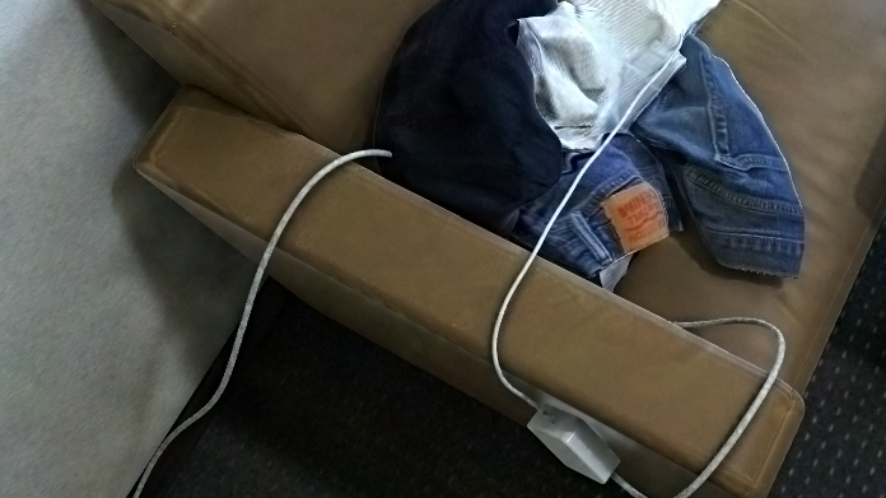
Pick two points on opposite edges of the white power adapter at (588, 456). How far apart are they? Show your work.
True size ≈ 7.6 cm
Endpoints: (552, 420), (608, 477)
Apparent size = sqrt((608 - 552)^2 + (477 - 420)^2) = 80 px
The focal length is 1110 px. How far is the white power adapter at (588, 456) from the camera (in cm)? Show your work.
Distance = focal length * true size / apparent size = 1110 * 7.6 / 80 = 105.5 cm
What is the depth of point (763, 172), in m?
1.21
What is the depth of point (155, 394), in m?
1.52
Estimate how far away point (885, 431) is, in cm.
163.0
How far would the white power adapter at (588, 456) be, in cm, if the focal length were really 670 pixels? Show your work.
Distance = focal length * true size / apparent size = 670 * 7.6 / 80 = 63.6 cm
